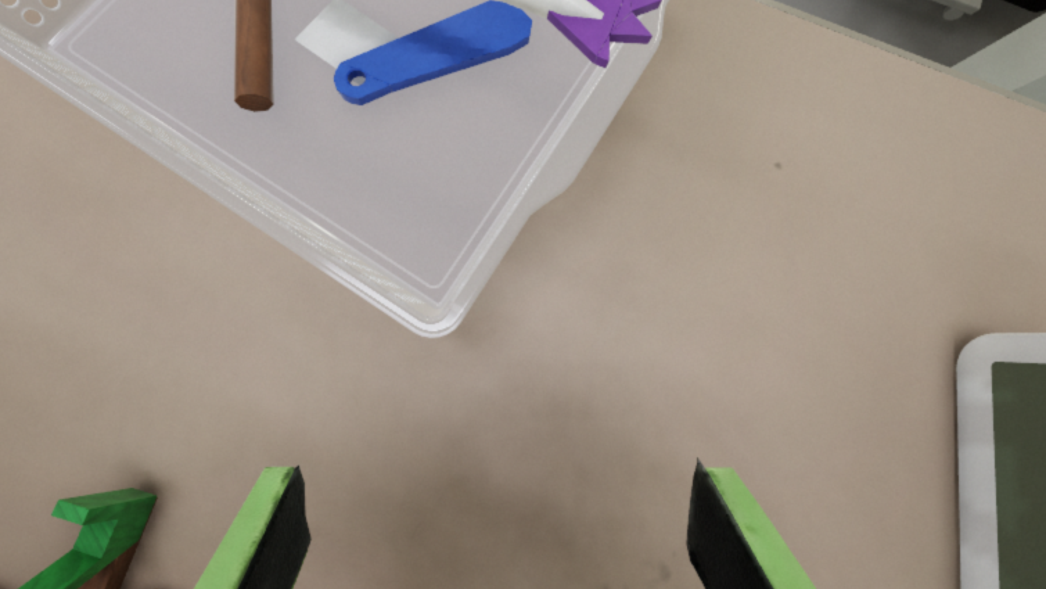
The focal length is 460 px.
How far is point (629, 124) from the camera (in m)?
0.251
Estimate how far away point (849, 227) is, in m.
0.240
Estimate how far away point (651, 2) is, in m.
0.174
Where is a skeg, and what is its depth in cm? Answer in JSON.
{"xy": [480, 39], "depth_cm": 24.9}
